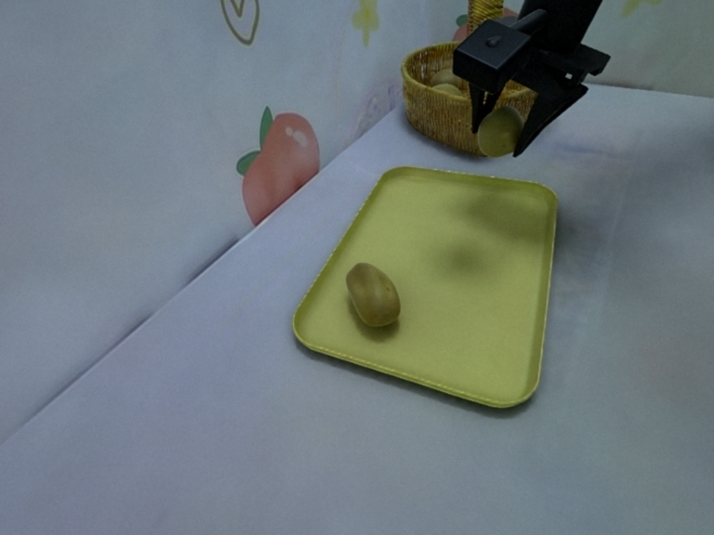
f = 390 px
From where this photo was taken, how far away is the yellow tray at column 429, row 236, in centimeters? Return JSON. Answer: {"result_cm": 44.4}
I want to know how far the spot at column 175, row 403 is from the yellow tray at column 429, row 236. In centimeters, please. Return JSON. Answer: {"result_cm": 30.5}
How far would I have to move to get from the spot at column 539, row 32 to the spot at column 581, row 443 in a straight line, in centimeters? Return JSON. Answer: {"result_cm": 31.9}
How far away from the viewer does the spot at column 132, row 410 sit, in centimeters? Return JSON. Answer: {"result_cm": 33.2}
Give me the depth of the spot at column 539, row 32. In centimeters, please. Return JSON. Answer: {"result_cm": 31.1}
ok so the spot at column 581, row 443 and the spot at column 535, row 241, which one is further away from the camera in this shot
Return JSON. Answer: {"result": "spot at column 535, row 241"}
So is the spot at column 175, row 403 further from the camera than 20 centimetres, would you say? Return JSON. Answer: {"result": true}
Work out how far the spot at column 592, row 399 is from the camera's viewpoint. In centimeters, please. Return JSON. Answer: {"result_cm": 30.1}
